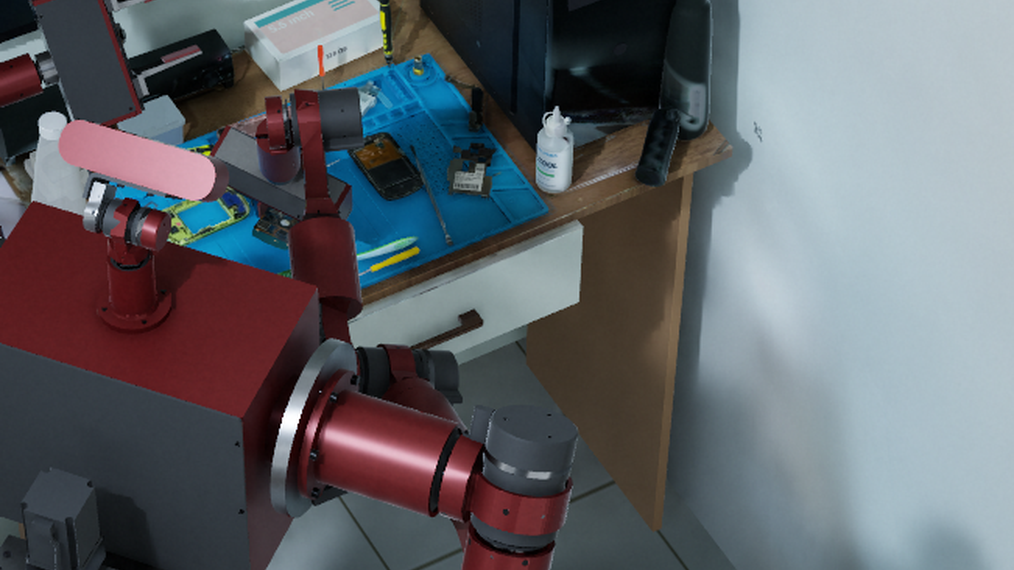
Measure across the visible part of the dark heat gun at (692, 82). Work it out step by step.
Physical size ≈ 6.0 cm
Edge pixels: (662, 76), (710, 86)
Size in pixels = √((710 - 662)² + (86 - 76)²) = 49 px
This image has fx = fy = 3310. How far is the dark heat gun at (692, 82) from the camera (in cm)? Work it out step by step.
Depth = focal length × physical size / size in pixels = 3310 × 6.0 / 49 = 405.3 cm
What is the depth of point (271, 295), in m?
3.167
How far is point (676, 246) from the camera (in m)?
4.256
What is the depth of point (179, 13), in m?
4.085
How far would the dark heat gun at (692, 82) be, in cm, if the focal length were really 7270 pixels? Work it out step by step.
Depth = focal length × physical size / size in pixels = 7270 × 6.0 / 49 = 890.2 cm
